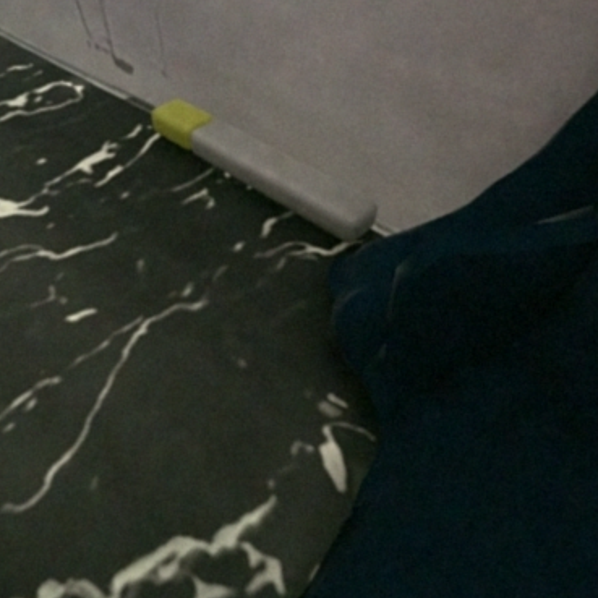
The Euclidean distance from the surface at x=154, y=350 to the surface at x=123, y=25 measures 19 cm.
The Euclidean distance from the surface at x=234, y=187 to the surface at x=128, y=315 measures 7 cm.
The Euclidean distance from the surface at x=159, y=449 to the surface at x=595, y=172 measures 12 cm.
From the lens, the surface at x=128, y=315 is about 16 cm away.
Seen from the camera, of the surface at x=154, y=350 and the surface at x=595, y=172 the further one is the surface at x=154, y=350.
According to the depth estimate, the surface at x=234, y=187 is 20 cm from the camera.
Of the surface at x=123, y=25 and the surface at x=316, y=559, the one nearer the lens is the surface at x=316, y=559.
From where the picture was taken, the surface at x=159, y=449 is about 13 cm away.
